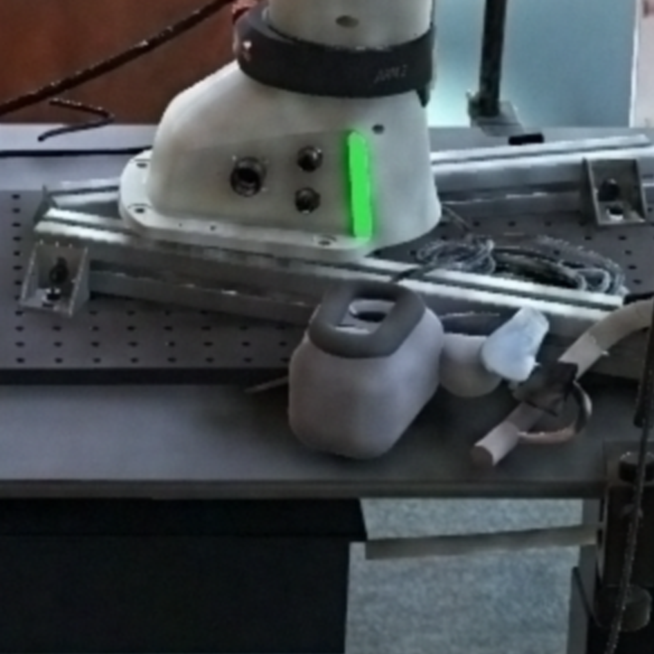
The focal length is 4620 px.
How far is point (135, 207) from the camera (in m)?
3.18
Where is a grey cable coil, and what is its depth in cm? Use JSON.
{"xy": [500, 265], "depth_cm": 322.6}
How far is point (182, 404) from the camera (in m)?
3.07
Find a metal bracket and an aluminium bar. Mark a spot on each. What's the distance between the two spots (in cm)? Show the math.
Metal bracket: at (626, 211), depth ≈ 332.4 cm
Aluminium bar: at (458, 171), depth ≈ 329.5 cm
Offset across the image ≈ 12.6 cm
Depth offset = 332.4 − 329.5 = 2.9 cm
Total distance = √(offset across the image² + depth offset²) = √(12.6² + 2.9²) = 12.9 cm
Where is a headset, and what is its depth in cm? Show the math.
Pixel: (388, 346)
Edges: (289, 368), (577, 368)
Span in pixels = 577 − 289 = 288 px
Actual span ≈ 18.6 cm
Depth = focal length × actual span / span in pixels = 4620 × 18.6 / 288 = 298.4 cm
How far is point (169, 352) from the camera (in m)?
3.11
